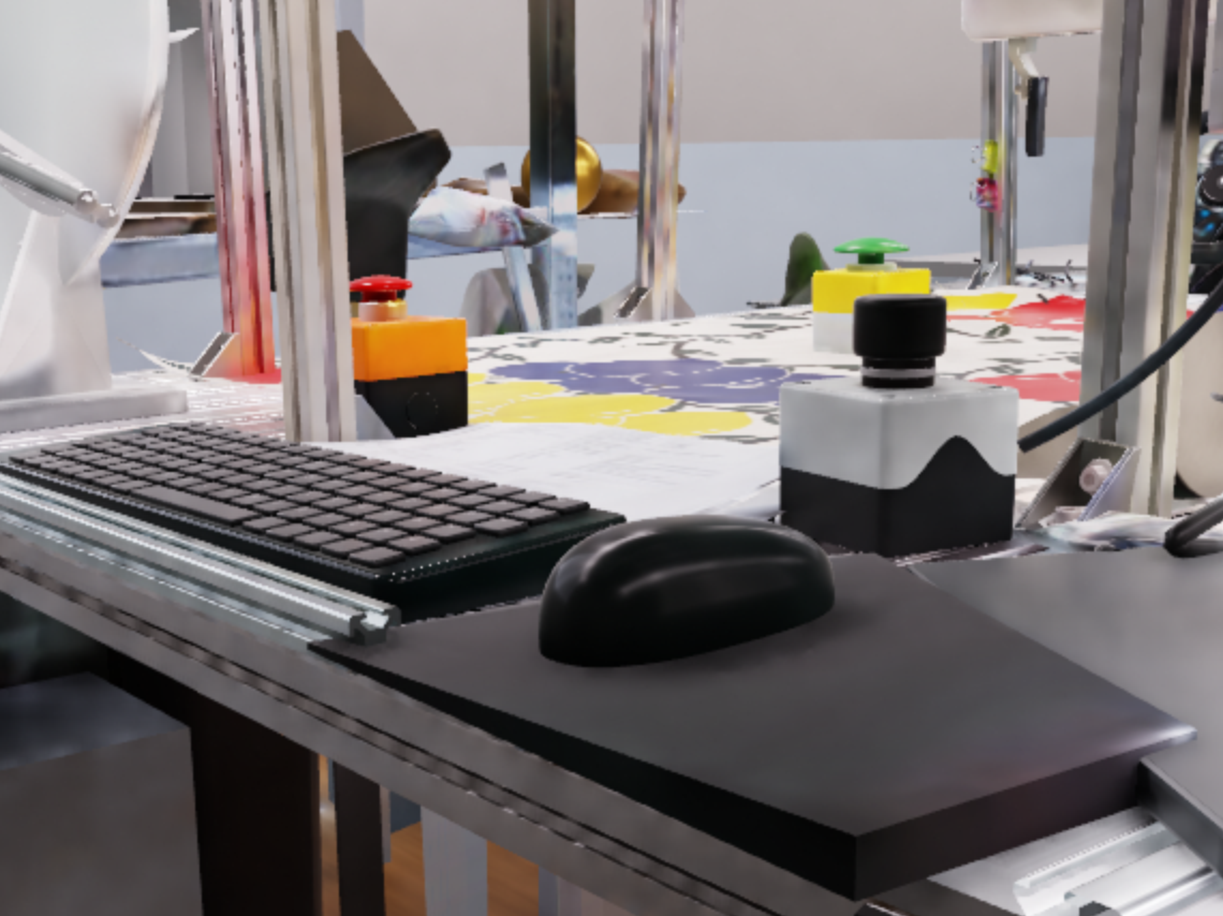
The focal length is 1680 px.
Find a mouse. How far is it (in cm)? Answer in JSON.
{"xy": [664, 612], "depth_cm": 49.3}
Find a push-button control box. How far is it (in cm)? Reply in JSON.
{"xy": [852, 481], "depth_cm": 67.2}
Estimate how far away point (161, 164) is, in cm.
209.5
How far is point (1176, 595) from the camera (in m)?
0.55
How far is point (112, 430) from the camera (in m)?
1.08
